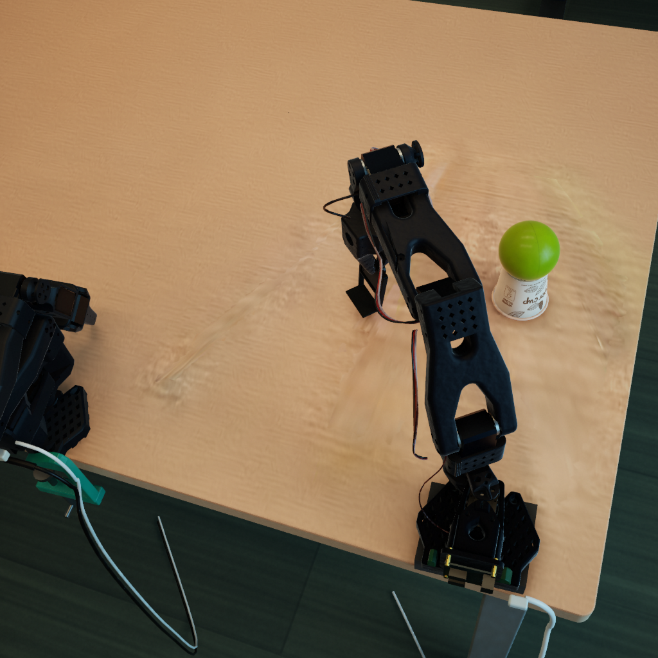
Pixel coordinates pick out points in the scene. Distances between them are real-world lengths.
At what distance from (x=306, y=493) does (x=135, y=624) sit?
0.837m

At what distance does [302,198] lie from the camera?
1022 mm

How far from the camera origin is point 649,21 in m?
2.291

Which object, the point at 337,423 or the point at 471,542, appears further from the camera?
the point at 337,423

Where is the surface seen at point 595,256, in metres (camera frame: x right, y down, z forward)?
(0.308, -0.083, 0.931)

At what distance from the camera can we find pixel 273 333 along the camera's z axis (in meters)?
0.910

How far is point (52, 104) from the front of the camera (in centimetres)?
116.8

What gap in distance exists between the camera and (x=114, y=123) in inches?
44.62

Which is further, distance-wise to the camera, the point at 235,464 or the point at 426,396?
the point at 235,464

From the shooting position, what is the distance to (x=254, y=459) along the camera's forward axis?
824mm

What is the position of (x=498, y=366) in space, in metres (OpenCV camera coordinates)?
(0.134, 0.030, 0.638)

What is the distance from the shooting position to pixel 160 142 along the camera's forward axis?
1102mm

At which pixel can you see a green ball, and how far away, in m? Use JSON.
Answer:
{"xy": [538, 258], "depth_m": 0.808}

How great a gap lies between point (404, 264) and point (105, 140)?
2.070ft

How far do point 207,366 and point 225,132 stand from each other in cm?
37.6

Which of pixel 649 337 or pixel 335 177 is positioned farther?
pixel 649 337

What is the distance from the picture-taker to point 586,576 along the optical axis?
73.1 centimetres

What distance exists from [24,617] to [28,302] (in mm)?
935
